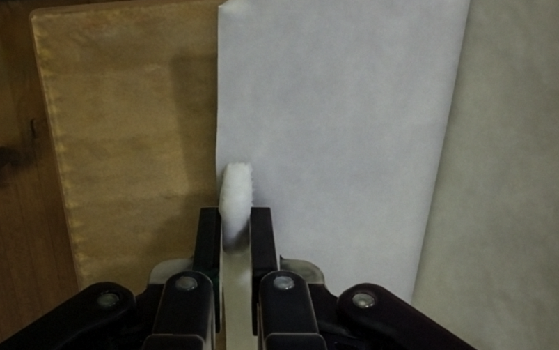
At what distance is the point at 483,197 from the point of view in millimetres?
159

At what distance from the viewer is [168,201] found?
186 millimetres

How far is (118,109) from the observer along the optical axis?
0.174 meters

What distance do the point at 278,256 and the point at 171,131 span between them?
5.8 cm

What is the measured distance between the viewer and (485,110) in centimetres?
15.3

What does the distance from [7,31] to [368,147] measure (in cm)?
107.5

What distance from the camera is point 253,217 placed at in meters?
0.156

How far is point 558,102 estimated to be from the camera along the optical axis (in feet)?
0.449

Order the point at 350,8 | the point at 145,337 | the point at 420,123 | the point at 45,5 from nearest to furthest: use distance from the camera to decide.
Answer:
1. the point at 145,337
2. the point at 350,8
3. the point at 420,123
4. the point at 45,5

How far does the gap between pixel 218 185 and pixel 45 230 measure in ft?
3.676

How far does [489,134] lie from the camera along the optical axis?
154mm

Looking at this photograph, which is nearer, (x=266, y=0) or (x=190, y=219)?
(x=266, y=0)

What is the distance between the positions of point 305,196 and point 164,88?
6.1 cm

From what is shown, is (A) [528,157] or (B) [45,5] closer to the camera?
(A) [528,157]

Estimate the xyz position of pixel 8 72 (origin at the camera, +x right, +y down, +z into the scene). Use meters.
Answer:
(-0.576, -0.218, 1.036)

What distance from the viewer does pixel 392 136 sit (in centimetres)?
16.4

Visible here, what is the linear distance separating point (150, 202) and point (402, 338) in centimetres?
10.8

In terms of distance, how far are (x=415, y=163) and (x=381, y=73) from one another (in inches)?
1.36

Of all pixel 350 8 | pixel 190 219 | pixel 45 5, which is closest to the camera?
pixel 350 8

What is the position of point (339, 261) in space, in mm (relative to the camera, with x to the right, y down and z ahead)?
(21, 31, 185)

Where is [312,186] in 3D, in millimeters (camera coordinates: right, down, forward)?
(10, 4, 169)

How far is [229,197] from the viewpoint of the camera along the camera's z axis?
0.154 m
